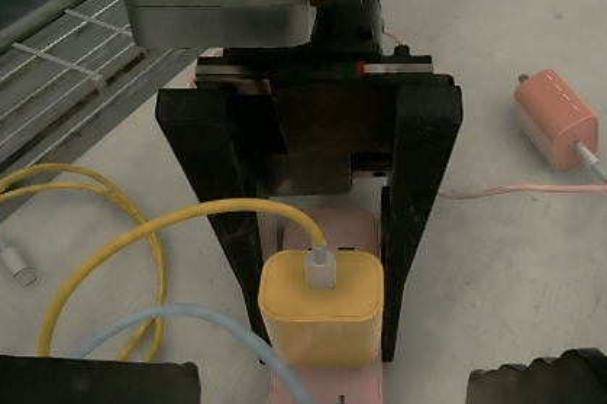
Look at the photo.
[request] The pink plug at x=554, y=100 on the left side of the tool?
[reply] Nope
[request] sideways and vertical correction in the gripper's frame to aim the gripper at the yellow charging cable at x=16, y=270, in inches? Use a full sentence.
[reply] The sideways and vertical offset from the gripper's axis to the yellow charging cable at x=16, y=270 is 6.6 inches left and 2.3 inches down.
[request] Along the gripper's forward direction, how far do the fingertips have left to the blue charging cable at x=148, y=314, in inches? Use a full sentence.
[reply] Depth-wise, along the approach, the blue charging cable at x=148, y=314 lies in front of the fingers by 1.4 inches.
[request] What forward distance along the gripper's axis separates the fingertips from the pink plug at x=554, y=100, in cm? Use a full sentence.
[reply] The pink plug at x=554, y=100 lies ahead of the gripper tips, along the gripper axis, by 20.0 centimetres.
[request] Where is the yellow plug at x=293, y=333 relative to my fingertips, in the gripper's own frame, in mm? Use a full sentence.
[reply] In the tool frame, the offset from the fingertips to the yellow plug at x=293, y=333 is 21 millimetres left, 42 millimetres down and 64 millimetres forward.
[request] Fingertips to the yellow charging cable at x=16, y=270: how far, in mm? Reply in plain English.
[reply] Straight-line range from the fingertips to the yellow charging cable at x=16, y=270: 222 millimetres.
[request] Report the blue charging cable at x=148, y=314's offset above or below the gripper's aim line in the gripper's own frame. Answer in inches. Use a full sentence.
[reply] The TCP, moving up or down in the tool frame to center on the blue charging cable at x=148, y=314, needs to go 0.5 inches down.
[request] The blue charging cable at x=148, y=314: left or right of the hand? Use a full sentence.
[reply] Horizontally, the blue charging cable at x=148, y=314 is offset from the gripper to the left.
